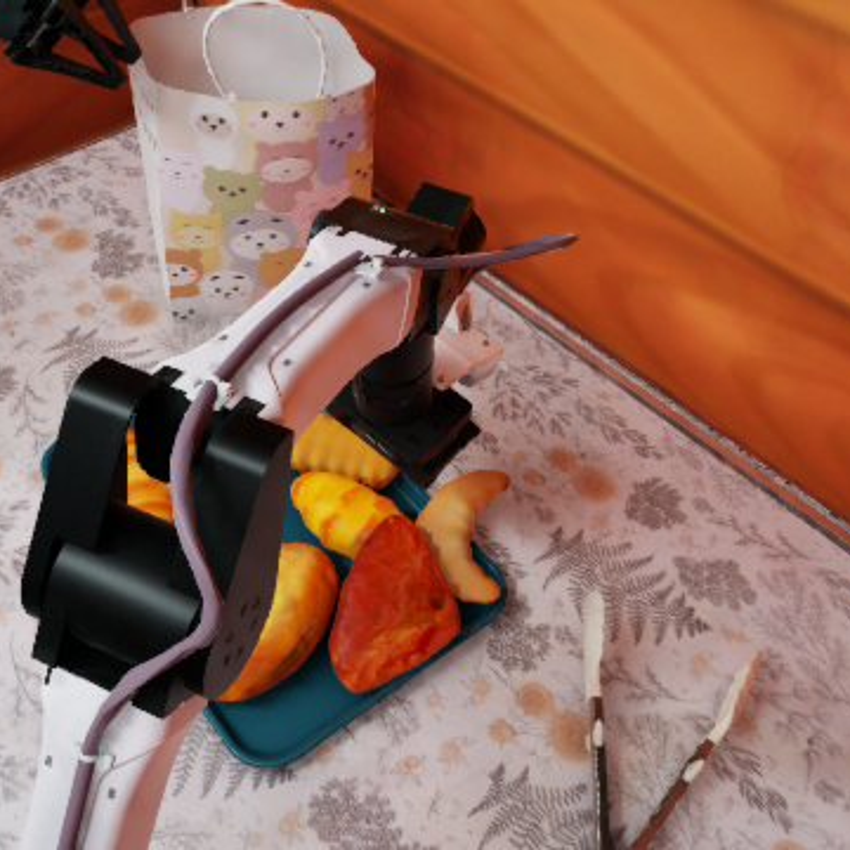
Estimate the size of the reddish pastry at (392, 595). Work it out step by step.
True size ≈ 10.1 cm
Edge pixels: (333, 628), (441, 569)
Size in the image = √((441 - 333)² + (628 - 569)²) = 123 px
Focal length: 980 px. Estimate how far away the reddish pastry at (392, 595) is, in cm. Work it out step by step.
Depth = focal length × true size / size in the image = 980 × 10.1 / 123 = 80.5 cm
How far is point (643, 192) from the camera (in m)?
0.939
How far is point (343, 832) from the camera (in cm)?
70.8
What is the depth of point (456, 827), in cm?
71.6
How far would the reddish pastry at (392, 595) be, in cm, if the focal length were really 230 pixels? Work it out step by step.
Depth = focal length × true size / size in the image = 230 × 10.1 / 123 = 18.9 cm
